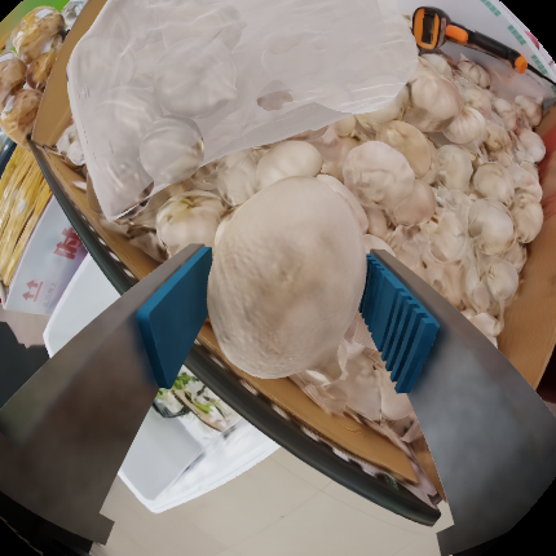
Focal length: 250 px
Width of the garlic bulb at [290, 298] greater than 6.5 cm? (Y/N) N
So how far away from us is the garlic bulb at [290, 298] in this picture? Approx. 0.058 m
